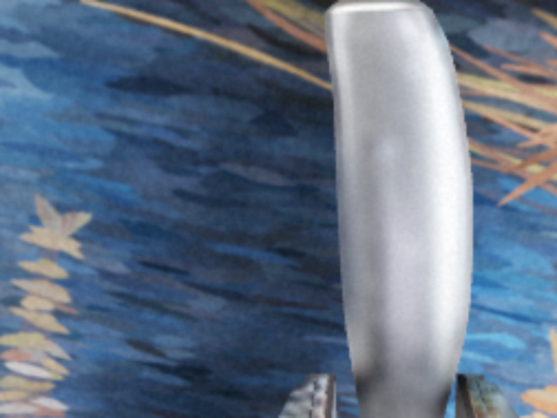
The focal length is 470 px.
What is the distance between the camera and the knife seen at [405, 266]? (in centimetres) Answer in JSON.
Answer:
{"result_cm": 9.7}
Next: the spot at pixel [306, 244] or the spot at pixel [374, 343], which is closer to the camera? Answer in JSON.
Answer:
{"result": "spot at pixel [374, 343]"}
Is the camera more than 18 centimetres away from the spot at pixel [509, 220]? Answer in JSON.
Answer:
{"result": false}
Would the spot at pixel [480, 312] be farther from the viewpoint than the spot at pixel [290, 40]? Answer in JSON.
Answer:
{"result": true}
